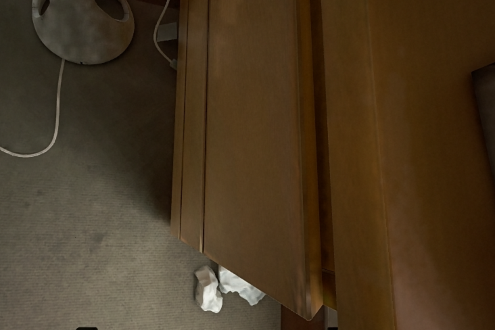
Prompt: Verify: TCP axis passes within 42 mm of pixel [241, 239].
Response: Yes

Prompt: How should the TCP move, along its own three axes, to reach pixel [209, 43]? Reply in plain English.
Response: The TCP reaches pixel [209, 43] after a tool-frame translation of 16 mm left, 123 mm up and 273 mm forward.

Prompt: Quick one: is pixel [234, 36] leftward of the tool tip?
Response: No

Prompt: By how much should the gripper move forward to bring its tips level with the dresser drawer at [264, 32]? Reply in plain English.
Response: Along the tool axis, the dresser drawer at [264, 32] sits beyond the tool tip by 91 mm.

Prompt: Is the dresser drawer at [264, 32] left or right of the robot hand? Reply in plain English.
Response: Horizontally, the dresser drawer at [264, 32] is offset from the gripper to the right.

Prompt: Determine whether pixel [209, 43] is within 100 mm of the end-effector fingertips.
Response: No

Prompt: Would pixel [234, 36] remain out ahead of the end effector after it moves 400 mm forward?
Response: No

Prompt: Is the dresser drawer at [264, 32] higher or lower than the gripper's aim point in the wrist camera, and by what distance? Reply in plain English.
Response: In the wrist view, the vertical jog that puts the tool tip in line with the dresser drawer at [264, 32] is 119 mm up.

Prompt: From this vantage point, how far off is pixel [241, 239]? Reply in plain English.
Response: The picture puts pixel [241, 239] at a depth of 193 mm.

